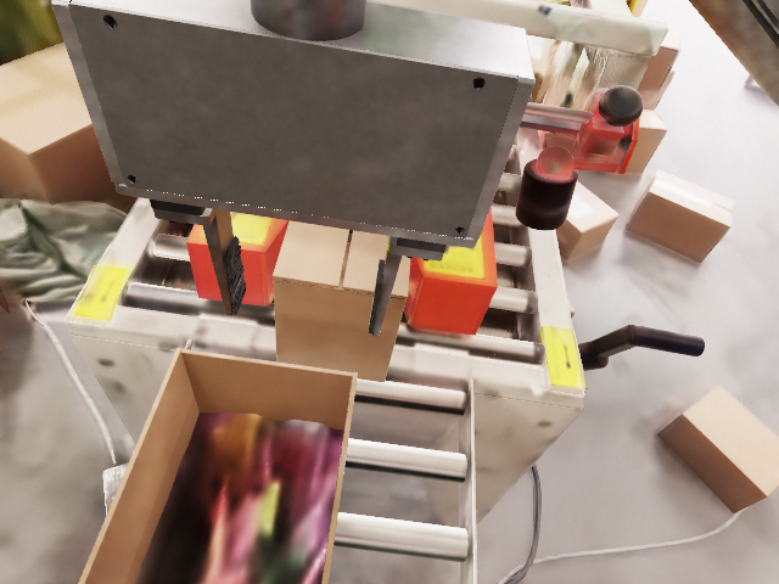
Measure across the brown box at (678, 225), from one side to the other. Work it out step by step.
True size ≈ 19.9 cm
Edges: (668, 248), (697, 185)
Size in the image = √((697 − 668)² + (248 − 185)²) = 69 px
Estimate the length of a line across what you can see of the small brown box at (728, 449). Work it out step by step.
True size ≈ 17.3 cm
Edges: (699, 478), (759, 419)
Size in the image = √((759 − 699)² + (478 − 419)²) = 84 px
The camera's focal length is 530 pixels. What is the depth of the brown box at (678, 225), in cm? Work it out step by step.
Depth = focal length × true size / size in the image = 530 × 19.9 / 69 = 152.9 cm
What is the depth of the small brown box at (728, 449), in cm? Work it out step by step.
Depth = focal length × true size / size in the image = 530 × 17.3 / 84 = 109.2 cm
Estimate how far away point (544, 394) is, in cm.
54.5
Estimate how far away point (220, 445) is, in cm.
34.2
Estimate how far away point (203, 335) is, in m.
0.535
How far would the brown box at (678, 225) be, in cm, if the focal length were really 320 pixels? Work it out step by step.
Depth = focal length × true size / size in the image = 320 × 19.9 / 69 = 92.3 cm
